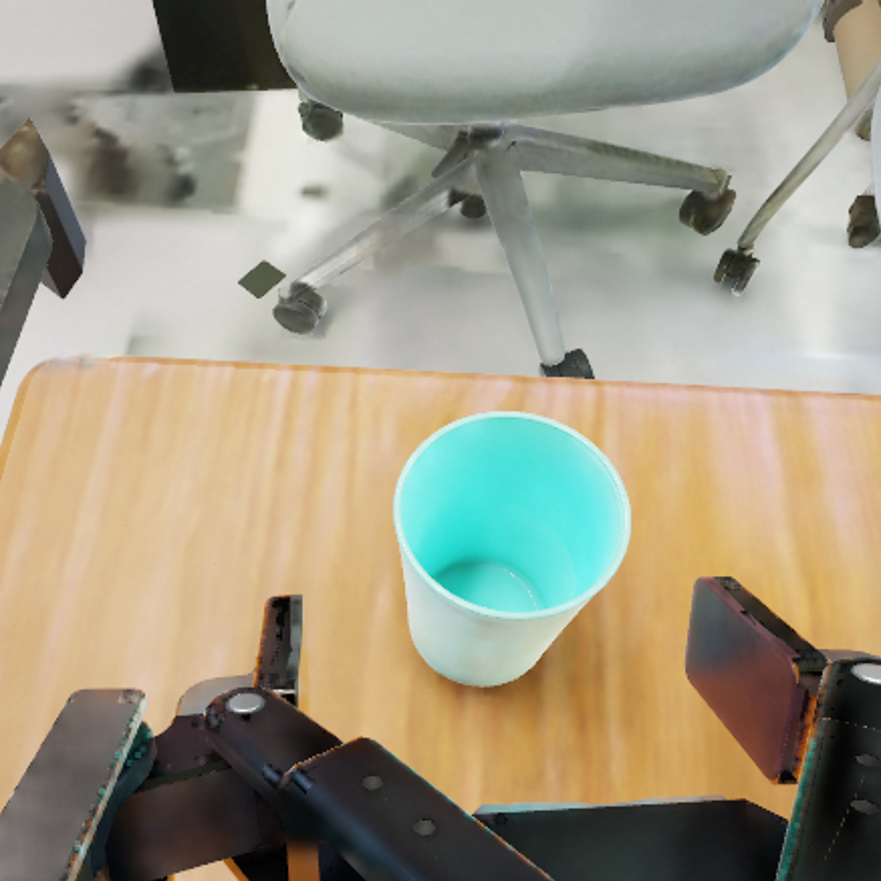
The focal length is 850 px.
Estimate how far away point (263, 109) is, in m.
1.45
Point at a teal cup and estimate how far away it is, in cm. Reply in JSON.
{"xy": [482, 601], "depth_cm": 23.9}
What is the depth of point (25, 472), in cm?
26.6
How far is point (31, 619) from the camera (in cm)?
24.6
